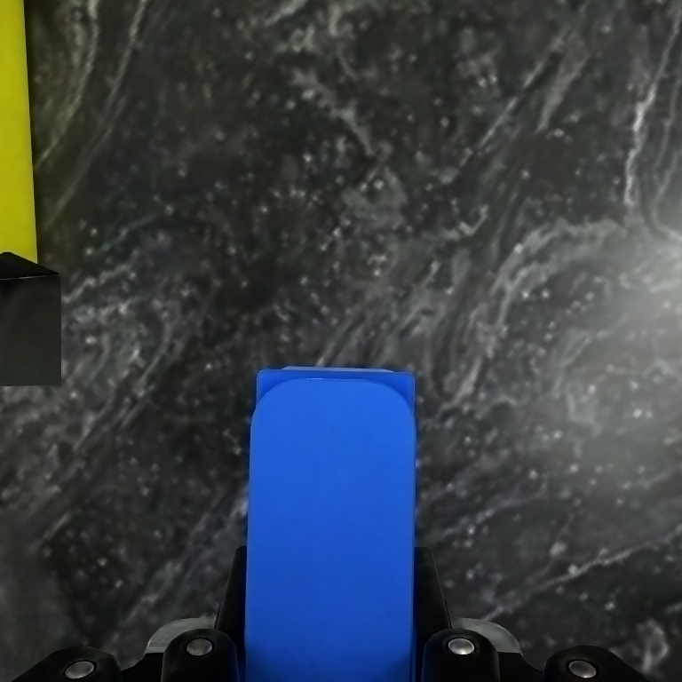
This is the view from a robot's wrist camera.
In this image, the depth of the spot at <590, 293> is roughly 9.4 inches.
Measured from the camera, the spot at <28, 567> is 9.2 inches away.
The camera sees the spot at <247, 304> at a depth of 9.3 inches.
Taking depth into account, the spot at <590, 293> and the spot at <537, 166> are 1.7 inches apart.
